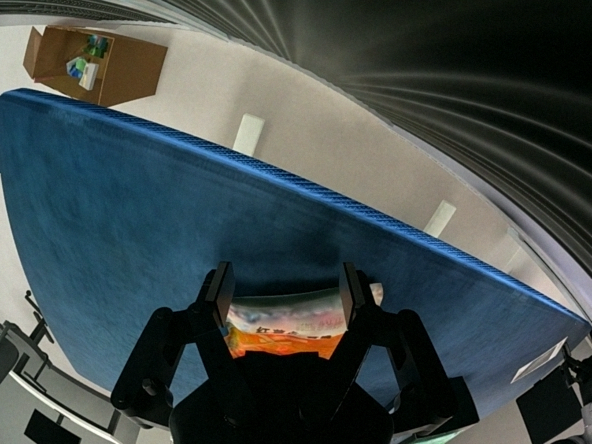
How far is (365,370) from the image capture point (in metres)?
0.25

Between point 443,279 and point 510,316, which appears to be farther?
point 510,316

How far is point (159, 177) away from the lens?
0.470 feet

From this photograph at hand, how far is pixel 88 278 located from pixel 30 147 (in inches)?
5.41

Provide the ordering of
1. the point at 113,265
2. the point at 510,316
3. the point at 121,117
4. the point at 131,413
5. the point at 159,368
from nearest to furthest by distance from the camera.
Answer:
1. the point at 131,413
2. the point at 159,368
3. the point at 121,117
4. the point at 113,265
5. the point at 510,316

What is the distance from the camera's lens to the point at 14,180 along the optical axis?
139 millimetres

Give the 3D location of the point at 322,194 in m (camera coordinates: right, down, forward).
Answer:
(0.016, -0.017, 0.158)

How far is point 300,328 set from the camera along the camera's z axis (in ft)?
0.56

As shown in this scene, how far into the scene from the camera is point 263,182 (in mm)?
145

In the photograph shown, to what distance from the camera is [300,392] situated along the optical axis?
0.267 ft

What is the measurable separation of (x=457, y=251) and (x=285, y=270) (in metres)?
0.15

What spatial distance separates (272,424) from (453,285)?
0.601 ft

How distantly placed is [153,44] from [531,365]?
1.27 m

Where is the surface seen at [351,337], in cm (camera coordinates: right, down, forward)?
(2.3, 4.8, 9.7)

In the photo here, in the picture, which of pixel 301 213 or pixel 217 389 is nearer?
pixel 217 389

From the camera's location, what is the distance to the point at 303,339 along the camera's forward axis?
0.19m

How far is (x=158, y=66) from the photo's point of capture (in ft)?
2.17
